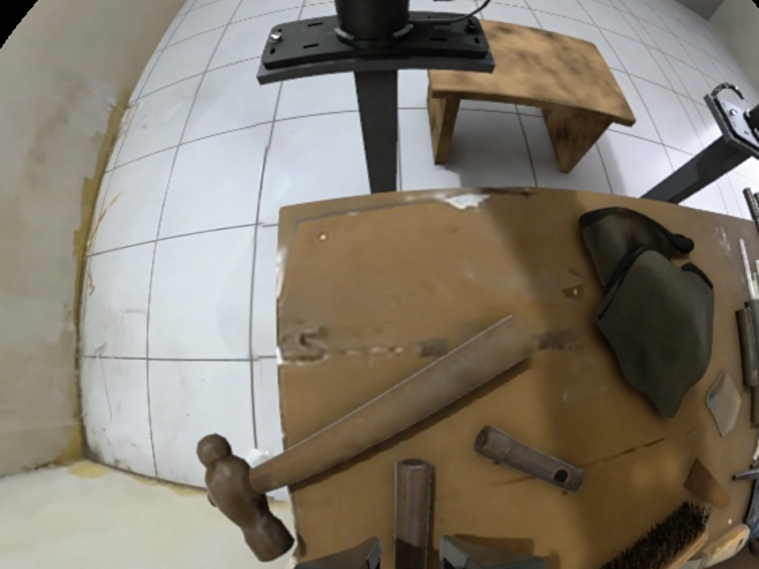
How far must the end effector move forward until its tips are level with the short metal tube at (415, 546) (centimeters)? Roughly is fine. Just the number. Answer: 1
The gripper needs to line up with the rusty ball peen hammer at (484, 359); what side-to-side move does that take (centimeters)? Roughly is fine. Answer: right 4
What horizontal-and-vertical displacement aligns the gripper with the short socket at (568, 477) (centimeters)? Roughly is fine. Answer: right 9 and up 3
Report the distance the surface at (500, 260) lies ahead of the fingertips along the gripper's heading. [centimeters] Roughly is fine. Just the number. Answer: 3
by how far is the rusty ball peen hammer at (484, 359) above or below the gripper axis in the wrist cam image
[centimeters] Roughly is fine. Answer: up 10
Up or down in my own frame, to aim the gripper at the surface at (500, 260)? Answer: up
